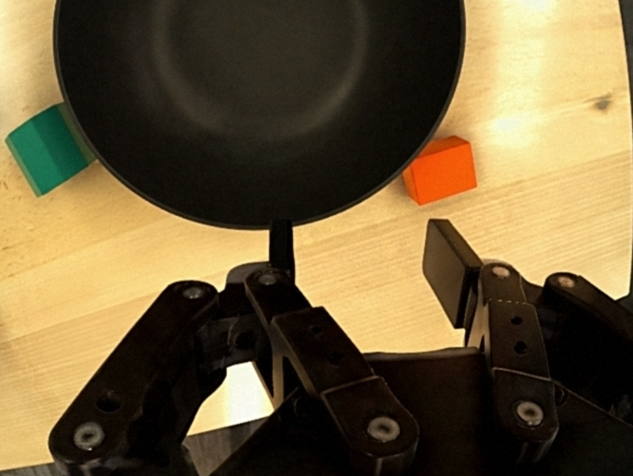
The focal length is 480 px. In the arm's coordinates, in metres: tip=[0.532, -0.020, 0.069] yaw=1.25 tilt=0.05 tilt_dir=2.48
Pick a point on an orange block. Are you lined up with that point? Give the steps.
Orange block: at (441, 166)
Going straight down, the gripper lands at: (337, 201)
Error right in the image: about 0.062 m
Error up in the image: about 0.007 m
Image right, in the arm's axes = (cos(yaw), sin(yaw)) = (cos(1.25), sin(1.25)) = (0.315, 0.949)
Image up, in the arm's axes = (-sin(yaw), cos(yaw)) = (-0.949, 0.315)
Move = error right * image right + error up * image up = 0.062 * (0.315, 0.949) + 0.007 * (-0.949, 0.315) = (0.013, 0.061) m
New position = tip + move = (0.532, -0.020) + (0.013, 0.061) = (0.545, 0.041) m
Distance to move = sqrt(0.013^2 + 0.061^2) = 0.062 m
Lined up (within 0.02 m)? 0.062 >= 0.02, so no
